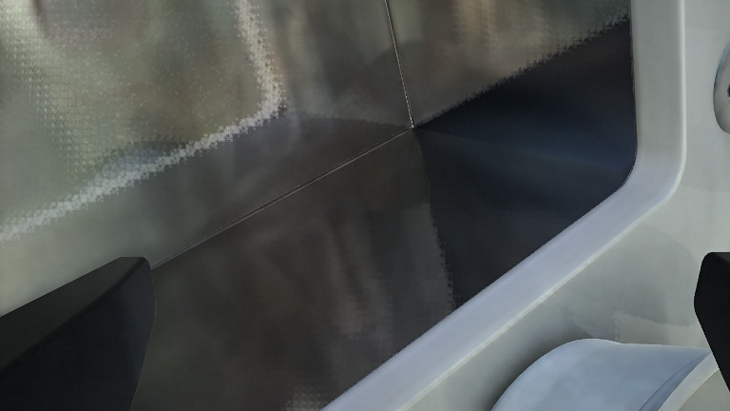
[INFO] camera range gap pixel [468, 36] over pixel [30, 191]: 2 inches.
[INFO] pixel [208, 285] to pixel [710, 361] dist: 8 inches.
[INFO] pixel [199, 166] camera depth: 13 inches.
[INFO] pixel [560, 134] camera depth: 13 inches.
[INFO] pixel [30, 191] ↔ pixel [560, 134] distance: 9 inches.
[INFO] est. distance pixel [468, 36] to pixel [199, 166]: 6 inches.
